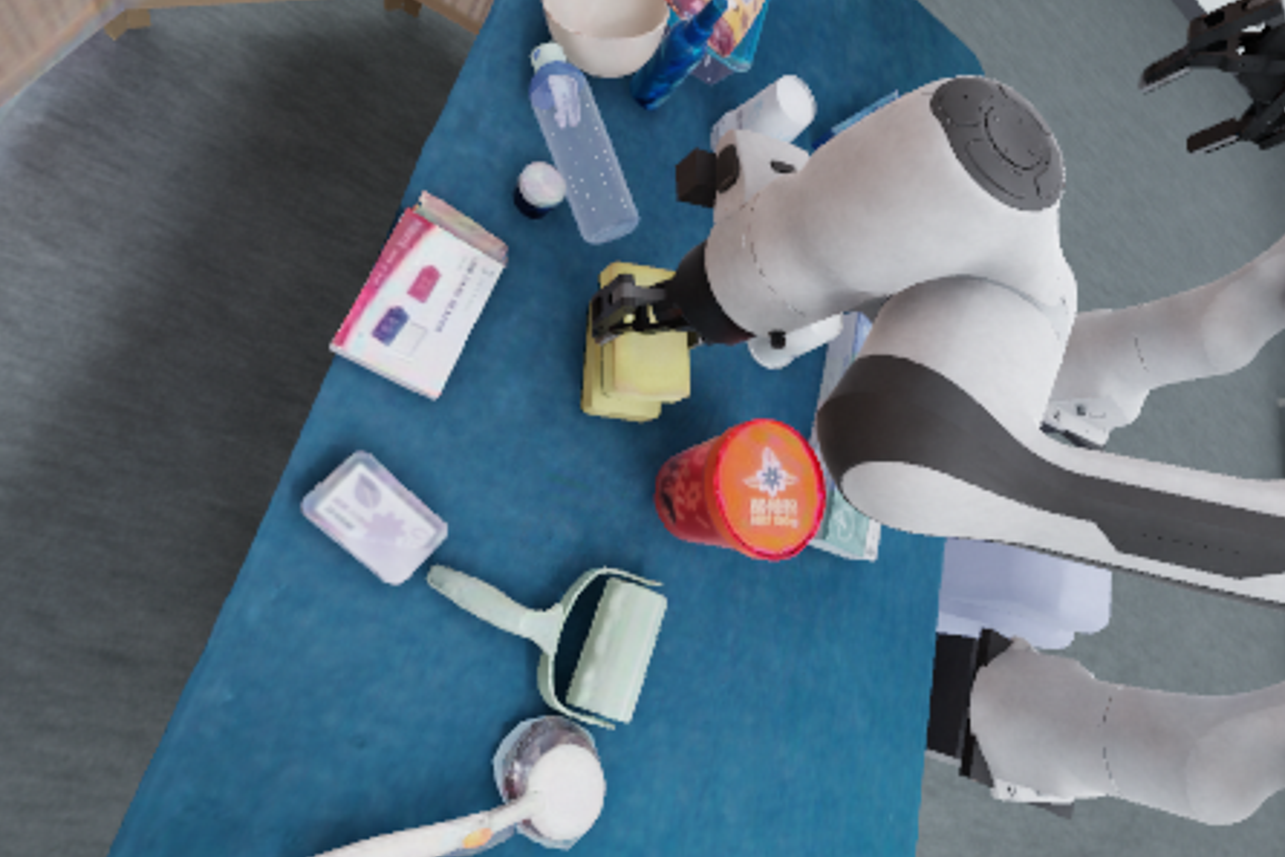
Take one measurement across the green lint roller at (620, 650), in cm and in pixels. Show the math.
Physical size ≈ 5.6 cm
Opposite edges: (586, 639), (649, 660)
Size in pixels = √((649 − 586)² + (660 − 639)²) = 66 px
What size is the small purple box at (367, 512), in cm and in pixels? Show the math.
Physical size ≈ 9.2 cm
Opposite edges: (326, 476), (424, 561)
Size in pixels = √((424 − 326)² + (561 − 476)²) = 130 px
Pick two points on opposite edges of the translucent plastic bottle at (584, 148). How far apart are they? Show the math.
Physical size ≈ 5.3 cm
Opposite edges: (554, 160), (608, 140)
Size in pixels = √((608 − 554)² + (160 − 140)²) = 58 px
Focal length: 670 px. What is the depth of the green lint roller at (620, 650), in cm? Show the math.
Distance from the camera = focal length × physical size ÷ size in pixels = 670 × 5.6 ÷ 66 = 56.8 cm
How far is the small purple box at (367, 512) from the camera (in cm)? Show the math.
Distance from the camera = focal length × physical size ÷ size in pixels = 670 × 9.2 ÷ 130 = 47.4 cm
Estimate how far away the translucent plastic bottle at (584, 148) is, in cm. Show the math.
Distance from the camera = focal length × physical size ÷ size in pixels = 670 × 5.3 ÷ 58 = 61.2 cm
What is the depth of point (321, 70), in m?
1.301
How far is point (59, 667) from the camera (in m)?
0.961
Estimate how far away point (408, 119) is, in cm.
137.1
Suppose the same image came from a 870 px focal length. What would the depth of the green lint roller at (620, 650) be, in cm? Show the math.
Distance from the camera = focal length × physical size ÷ size in pixels = 870 × 5.6 ÷ 66 = 73.8 cm
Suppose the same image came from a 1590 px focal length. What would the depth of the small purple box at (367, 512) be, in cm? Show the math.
Distance from the camera = focal length × physical size ÷ size in pixels = 1590 × 9.2 ÷ 130 = 112.5 cm
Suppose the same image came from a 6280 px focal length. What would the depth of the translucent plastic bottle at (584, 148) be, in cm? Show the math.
Distance from the camera = focal length × physical size ÷ size in pixels = 6280 × 5.3 ÷ 58 = 573.9 cm
